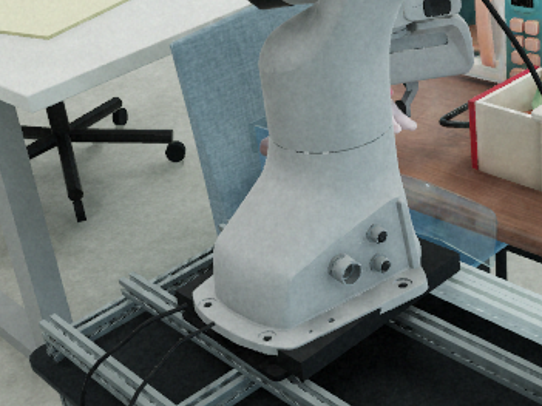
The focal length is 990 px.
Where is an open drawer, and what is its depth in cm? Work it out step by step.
Position in the image: (514, 144)
Edges: (482, 92), (533, 188)
Size in the image = sqrt((533 - 482)^2 + (188 - 92)^2) = 109 px
Physical size ≈ 11.6 cm
Depth = focal length * physical size / size in the image = 990 * 11.6 / 109 = 105.4 cm
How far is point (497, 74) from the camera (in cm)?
129.2
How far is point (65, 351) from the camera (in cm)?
93.5
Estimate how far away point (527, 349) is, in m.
0.87
